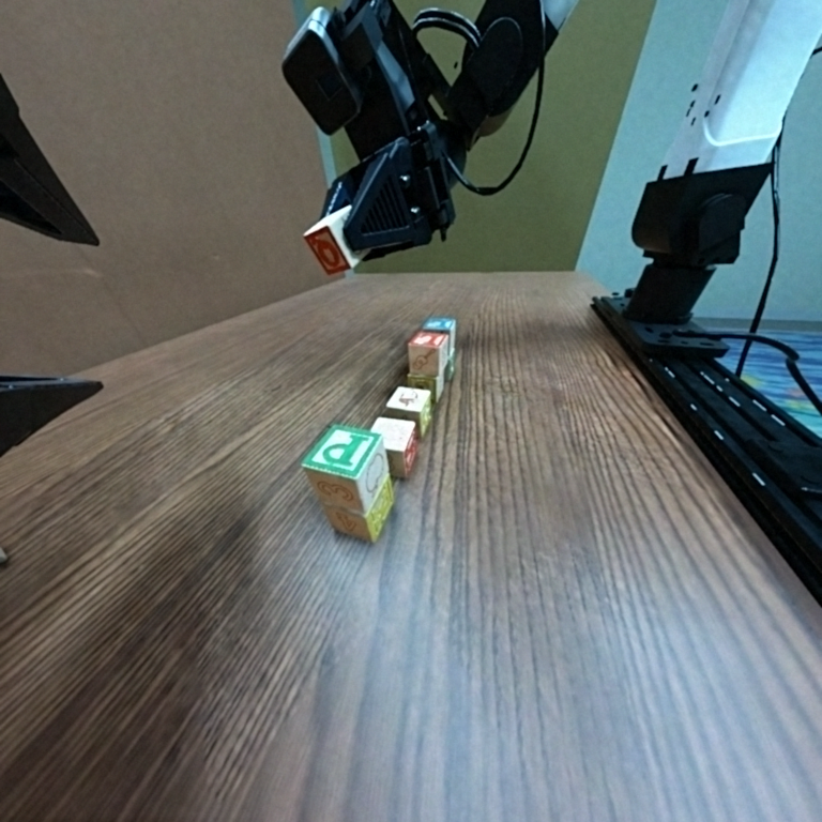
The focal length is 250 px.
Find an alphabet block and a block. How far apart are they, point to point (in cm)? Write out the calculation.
Alphabet block: pixel (338, 249), depth ~ 17.4 cm
Block: pixel (349, 461), depth ~ 11.4 cm
Difference across the image ~ 13.9 cm
Depth difference = 17.4 - 11.4 = 6.0 cm
Total distance = sqrt(difference across the image**2 + depth difference**2) = sqrt(13.9**2 + 6.0**2) = 15.1 cm
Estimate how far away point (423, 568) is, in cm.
13.3
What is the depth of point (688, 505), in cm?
15.2
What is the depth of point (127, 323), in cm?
41.0
